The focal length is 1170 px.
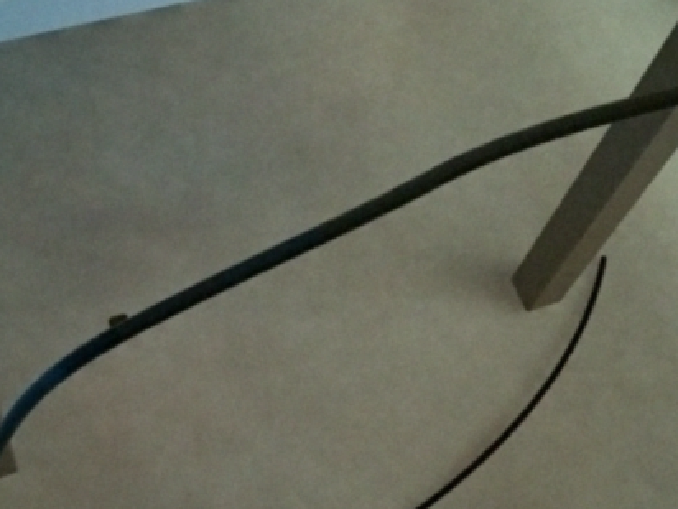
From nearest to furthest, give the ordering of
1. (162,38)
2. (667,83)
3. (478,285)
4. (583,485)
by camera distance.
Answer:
(667,83) → (583,485) → (478,285) → (162,38)

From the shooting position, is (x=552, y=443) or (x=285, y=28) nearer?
(x=552, y=443)

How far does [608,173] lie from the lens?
3.150 feet

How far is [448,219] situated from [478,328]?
0.123 m

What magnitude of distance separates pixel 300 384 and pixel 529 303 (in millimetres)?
244

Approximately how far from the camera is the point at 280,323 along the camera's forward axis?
3.719 feet

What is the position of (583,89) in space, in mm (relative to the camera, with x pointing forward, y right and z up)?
(1315, 273, 184)

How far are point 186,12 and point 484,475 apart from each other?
1.939 feet

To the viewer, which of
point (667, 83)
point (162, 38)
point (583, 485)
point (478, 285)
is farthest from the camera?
point (162, 38)

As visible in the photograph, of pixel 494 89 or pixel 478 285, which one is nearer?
pixel 478 285

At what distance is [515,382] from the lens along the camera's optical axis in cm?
114.3

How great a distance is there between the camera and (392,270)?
1.177 metres

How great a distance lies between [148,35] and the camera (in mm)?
1262

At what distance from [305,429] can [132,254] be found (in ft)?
0.792

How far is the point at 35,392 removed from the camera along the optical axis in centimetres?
40.7

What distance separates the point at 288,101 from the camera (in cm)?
125.0

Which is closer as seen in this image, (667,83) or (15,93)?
(667,83)

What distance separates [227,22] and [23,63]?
0.739ft

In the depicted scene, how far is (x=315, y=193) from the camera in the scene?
120.4 cm

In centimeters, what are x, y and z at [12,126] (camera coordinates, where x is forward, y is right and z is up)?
(118.7, -33.4, 13.1)

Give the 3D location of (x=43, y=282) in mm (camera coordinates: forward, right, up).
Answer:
(1116, -283, -27)

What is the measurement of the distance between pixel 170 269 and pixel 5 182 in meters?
0.189

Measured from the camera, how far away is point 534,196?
4.074 feet
